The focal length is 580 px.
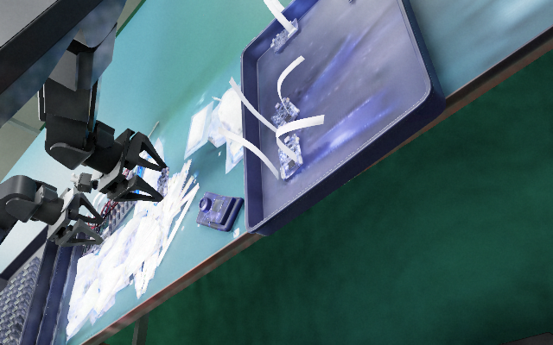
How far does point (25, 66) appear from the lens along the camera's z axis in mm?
520

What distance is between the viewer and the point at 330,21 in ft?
2.85

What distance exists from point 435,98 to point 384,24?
7.88 inches

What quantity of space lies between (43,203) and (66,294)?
8.60 inches

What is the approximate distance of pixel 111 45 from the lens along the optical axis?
0.73 meters

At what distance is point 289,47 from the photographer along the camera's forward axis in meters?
0.94

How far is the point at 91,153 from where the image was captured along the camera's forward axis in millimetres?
888

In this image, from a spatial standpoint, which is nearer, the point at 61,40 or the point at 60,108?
the point at 61,40

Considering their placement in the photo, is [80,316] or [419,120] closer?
[419,120]

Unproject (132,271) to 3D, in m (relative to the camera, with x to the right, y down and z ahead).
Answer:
(-0.257, 0.177, 1.032)

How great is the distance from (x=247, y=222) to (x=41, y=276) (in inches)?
26.17

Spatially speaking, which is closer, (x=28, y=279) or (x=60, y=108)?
(x=60, y=108)

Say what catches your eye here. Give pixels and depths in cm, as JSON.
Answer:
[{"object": "white packet", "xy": [193, 138], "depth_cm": 108.6}, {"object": "circuit board", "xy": [279, 39], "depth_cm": 96.2}]

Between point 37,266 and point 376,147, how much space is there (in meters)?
0.89

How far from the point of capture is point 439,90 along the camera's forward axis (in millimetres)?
607

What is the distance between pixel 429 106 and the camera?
0.59m

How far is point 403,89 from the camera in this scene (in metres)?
0.67

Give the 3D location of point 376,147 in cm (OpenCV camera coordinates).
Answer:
(11.0, -2.7, 63.6)
